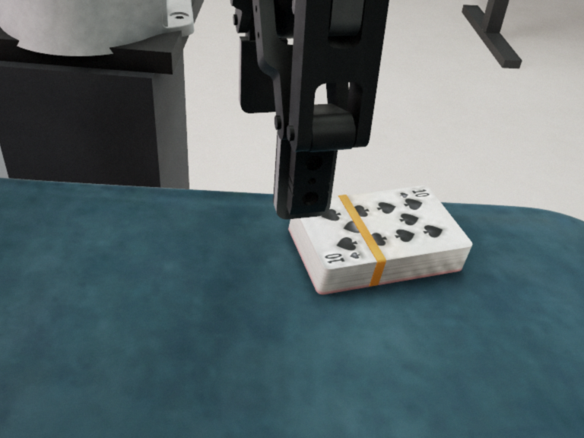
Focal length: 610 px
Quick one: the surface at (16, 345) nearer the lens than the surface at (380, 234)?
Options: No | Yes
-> Yes
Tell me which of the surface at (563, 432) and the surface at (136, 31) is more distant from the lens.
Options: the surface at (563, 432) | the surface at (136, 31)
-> the surface at (136, 31)
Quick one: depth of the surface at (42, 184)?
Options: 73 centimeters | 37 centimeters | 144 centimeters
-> 37 centimeters
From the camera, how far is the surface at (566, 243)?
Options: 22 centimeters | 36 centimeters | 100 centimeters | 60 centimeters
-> 36 centimeters
